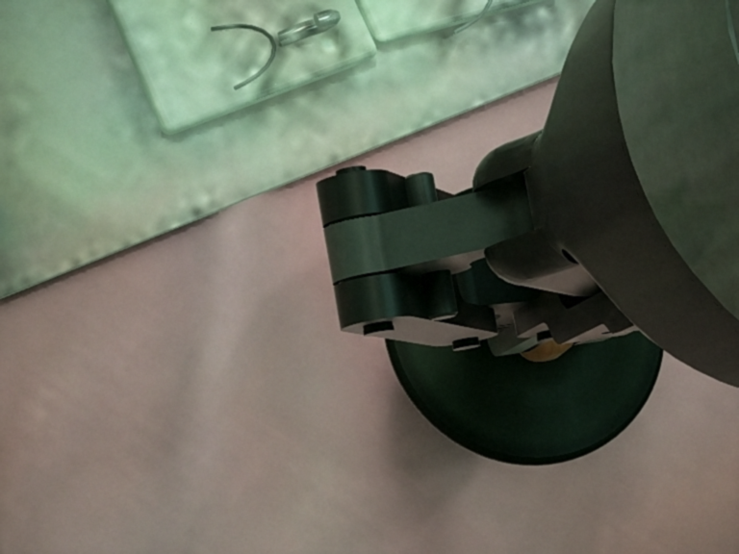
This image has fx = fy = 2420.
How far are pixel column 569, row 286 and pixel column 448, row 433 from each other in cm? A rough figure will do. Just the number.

10

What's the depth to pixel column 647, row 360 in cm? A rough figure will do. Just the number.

50

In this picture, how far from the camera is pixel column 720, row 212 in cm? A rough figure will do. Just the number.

29

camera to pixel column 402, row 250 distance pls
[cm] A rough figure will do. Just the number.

38

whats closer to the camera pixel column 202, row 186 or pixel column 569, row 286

pixel column 569, row 286

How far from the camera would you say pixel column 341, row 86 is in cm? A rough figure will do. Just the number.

54

